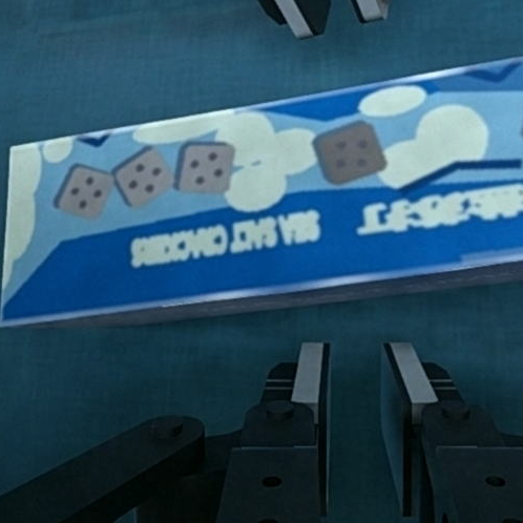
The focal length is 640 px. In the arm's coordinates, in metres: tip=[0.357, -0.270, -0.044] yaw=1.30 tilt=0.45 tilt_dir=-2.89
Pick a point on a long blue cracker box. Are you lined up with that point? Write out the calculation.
Long blue cracker box: at (200, 241)
Spot straight below the gripper: (382, 392)
Error right in the picture ~ -0.036 m
Error up in the picture ~ 0.035 m
Picture right, in the arm's axes = (cos(yaw), sin(yaw)) = (cos(1.30), sin(1.30)) = (0.267, 0.964)
Picture up, in the arm's axes = (-sin(yaw), cos(yaw)) = (-0.964, 0.267)
Move = error right * picture right + error up * picture up = -0.036 * (0.267, 0.964) + 0.035 * (-0.964, 0.267) = (-0.043, -0.025) m
Target = tip + move = (0.357, -0.270) + (-0.043, -0.025) = (0.314, -0.295) m
Length of the move = sqrt((-0.043)**2 + (-0.025)**2) = 0.050 m
Lined up (within 0.02 m)? 0.050 >= 0.02, so no
